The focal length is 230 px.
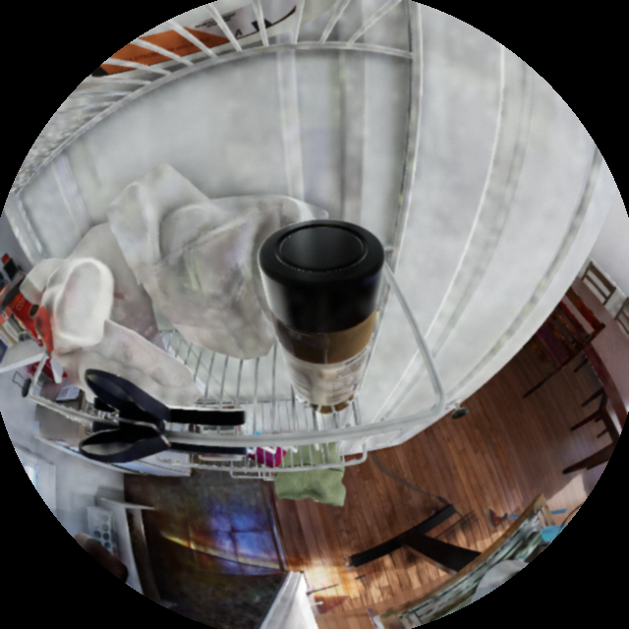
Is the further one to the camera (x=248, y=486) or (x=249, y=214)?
(x=248, y=486)

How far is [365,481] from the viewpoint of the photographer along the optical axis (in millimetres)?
1029

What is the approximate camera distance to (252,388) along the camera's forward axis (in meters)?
0.317

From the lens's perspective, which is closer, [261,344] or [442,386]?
[442,386]

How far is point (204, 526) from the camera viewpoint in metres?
0.801

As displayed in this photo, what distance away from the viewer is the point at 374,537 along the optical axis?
0.779m

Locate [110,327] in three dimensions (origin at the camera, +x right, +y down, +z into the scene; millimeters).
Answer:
(-131, 9, 104)

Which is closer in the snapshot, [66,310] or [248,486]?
[66,310]

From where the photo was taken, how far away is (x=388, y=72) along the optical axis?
0.218ft

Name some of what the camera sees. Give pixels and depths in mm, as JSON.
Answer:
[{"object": "chair", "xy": [560, 340], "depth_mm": 850}, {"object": "black clip", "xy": [113, 441], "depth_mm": 50}, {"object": "spice jar", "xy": [326, 381], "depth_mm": 96}]

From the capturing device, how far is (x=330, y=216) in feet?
0.478

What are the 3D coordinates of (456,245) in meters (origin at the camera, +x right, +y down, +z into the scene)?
(0.119, -0.058, 0.158)

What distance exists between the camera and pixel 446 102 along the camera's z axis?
2.99 inches

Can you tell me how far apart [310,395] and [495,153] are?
0.716 feet

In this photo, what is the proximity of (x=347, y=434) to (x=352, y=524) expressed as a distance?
1368 mm

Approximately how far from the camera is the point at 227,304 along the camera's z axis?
0.115 metres

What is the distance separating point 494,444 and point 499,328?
58.41 inches

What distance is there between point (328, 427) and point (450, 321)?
444mm
